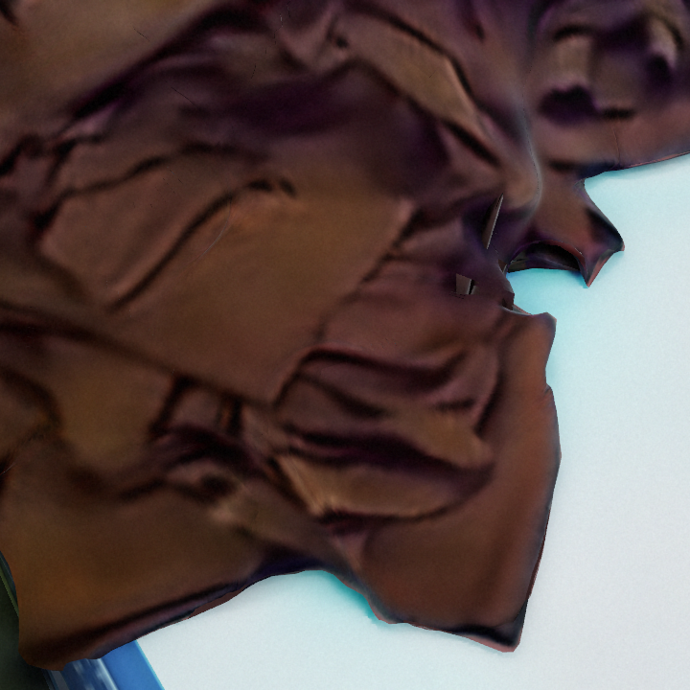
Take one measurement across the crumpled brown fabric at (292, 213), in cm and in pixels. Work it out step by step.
Real span ≈ 13.8 cm
Edges: (130, 314), (469, 105)
Span in pixels = sqrt((469 - 130)^2 + (314 - 105)^2) = 398 px
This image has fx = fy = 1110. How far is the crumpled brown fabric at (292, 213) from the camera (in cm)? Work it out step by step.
Depth = focal length * real span / span in pixels = 1110 * 13.8 / 398 = 38.5 cm
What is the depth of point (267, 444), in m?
0.37
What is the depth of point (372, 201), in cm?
38.1
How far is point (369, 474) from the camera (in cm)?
35.6
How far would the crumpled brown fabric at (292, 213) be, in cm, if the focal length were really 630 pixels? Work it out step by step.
Depth = focal length * real span / span in pixels = 630 * 13.8 / 398 = 21.8 cm
